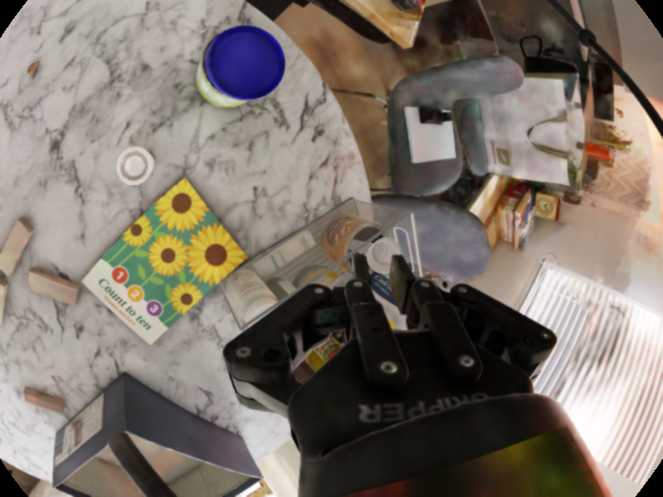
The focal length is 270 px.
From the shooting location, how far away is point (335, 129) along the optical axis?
376mm

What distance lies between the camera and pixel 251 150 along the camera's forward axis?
0.320 m

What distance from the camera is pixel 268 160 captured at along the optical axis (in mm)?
338

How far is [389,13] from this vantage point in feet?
1.245

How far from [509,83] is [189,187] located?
0.989m

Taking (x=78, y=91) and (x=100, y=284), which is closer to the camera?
(x=78, y=91)

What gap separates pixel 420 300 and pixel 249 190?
0.285 m

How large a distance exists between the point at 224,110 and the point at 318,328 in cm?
28.9

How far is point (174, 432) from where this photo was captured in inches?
11.18

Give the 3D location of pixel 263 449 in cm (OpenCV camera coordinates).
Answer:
(-16.4, 48.7, 51.6)

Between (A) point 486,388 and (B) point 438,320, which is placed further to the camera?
(B) point 438,320

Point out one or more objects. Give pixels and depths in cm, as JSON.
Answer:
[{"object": "bag", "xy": [547, 144], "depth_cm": 83.0}, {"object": "white slab", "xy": [430, 140], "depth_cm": 89.3}, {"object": "blue lid", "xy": [255, 72], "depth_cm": 23.2}, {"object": "sunflower booklet", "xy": [155, 253], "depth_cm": 28.1}]

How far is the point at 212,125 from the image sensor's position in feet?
0.924

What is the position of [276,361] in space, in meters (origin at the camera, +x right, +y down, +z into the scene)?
(-0.017, 0.035, 0.078)

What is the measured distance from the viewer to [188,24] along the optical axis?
21.4cm

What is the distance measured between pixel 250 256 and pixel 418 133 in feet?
2.482

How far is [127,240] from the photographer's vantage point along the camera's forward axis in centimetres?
25.7

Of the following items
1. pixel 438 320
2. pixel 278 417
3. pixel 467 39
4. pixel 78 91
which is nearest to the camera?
pixel 438 320
